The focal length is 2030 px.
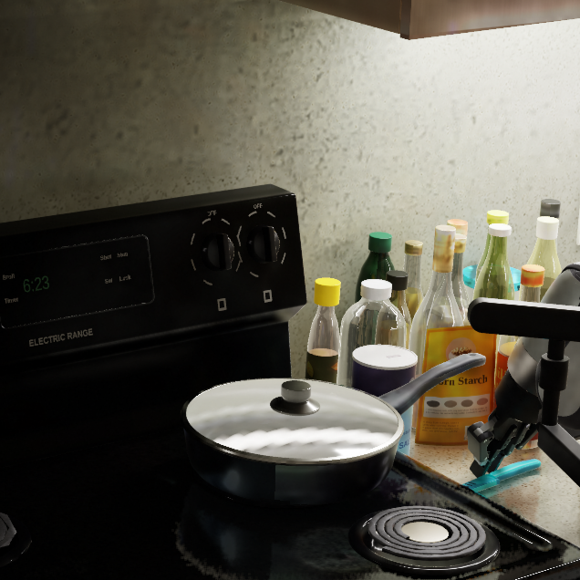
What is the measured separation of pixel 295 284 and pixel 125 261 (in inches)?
10.54

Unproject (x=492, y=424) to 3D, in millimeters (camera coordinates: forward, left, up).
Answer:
(2573, -257, -170)

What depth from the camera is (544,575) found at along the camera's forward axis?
2.279 metres

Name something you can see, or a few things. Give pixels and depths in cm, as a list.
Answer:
- frying pan [361,475]: 240.1 cm
- bottle [501,276]: 284.4 cm
- cyan knife [495,477]: 263.6 cm
- glass pan lid [237,418]: 244.6 cm

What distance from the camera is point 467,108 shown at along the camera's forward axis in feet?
9.792

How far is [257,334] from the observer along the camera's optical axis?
2.726 m

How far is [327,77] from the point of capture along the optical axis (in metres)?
2.809

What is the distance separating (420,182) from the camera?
9.740ft

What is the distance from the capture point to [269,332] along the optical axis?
2.738 m

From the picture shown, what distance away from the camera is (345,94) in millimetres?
2836

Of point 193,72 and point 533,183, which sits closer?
point 193,72

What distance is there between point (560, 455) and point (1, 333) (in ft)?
2.637

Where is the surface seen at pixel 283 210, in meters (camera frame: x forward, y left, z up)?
(2.687, 0.009, 0.106)

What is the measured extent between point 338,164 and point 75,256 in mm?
511

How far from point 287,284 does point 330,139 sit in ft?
0.847

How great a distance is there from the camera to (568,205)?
3172 mm

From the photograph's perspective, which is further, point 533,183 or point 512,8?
point 533,183

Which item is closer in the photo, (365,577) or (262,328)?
(365,577)
